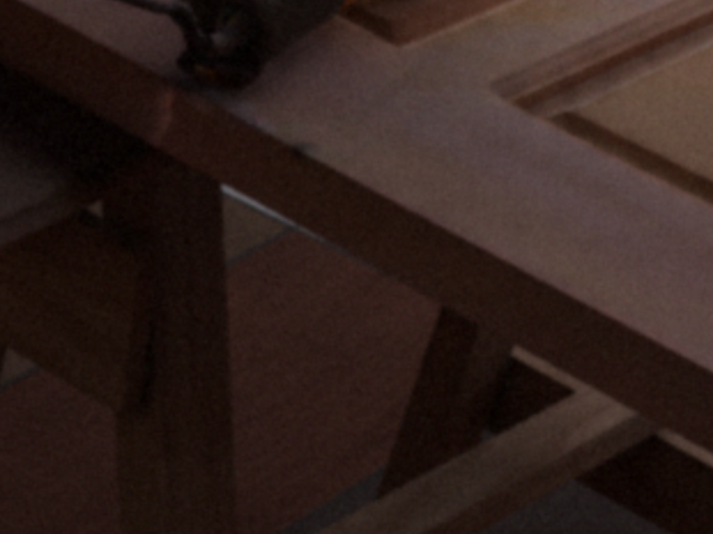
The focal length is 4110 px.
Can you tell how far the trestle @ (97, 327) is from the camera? The depth is 223 centimeters.
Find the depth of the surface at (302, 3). 210 centimeters, roughly.
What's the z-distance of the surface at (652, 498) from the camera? The camera is 292 centimeters from the surface at (652, 498).
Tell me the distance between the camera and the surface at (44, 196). 206 centimeters, roughly.
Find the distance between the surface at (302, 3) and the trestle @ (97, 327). Just about 24 centimeters.
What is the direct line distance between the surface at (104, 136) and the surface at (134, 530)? I get 28 centimeters.
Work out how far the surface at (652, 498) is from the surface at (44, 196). Roughly 96 centimeters.
